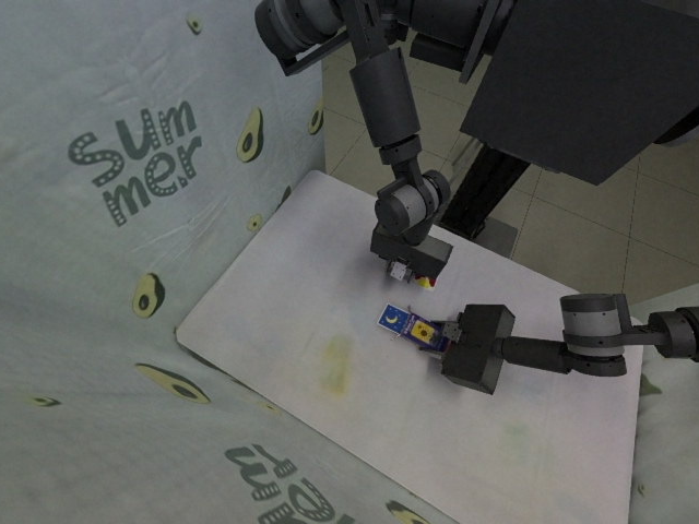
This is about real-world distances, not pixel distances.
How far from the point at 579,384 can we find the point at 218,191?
87.8cm

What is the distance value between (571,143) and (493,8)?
0.261 metres

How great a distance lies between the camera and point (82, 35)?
28.5cm

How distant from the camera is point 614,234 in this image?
5.535 feet

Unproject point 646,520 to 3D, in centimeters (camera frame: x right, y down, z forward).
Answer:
(53.6, 46.6, 49.8)

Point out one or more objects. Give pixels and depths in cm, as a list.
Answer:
- tarot card box [430,340]: 62.8 cm

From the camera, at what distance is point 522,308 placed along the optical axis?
696 millimetres

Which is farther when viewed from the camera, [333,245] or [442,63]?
[333,245]

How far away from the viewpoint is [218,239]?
0.627 meters

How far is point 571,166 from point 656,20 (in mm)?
224

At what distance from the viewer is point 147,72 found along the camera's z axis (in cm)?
34.9

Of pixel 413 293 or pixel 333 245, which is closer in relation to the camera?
pixel 413 293

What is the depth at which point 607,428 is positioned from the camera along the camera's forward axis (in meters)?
0.588

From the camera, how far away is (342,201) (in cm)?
81.7

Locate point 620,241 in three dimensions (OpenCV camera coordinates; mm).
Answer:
(1636, -123, 1665)

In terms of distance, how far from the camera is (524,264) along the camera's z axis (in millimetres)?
1579

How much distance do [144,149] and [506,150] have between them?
62.6cm
